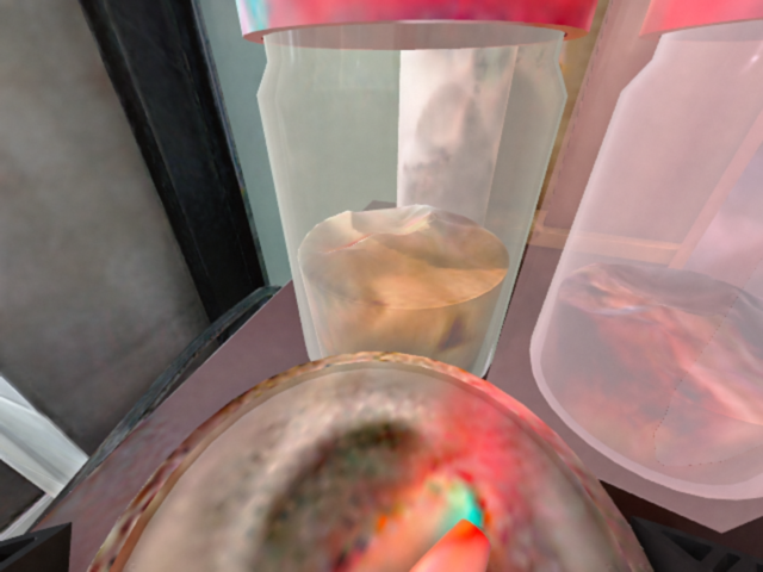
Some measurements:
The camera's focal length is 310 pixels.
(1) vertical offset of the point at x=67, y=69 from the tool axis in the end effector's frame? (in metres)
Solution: up: 0.221 m
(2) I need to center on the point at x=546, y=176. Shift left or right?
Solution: right
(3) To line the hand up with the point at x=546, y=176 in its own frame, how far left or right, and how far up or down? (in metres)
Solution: right: 0.112 m, up: 0.127 m
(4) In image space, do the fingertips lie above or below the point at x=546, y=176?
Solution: below
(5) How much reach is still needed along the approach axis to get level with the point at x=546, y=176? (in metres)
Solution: about 0.132 m
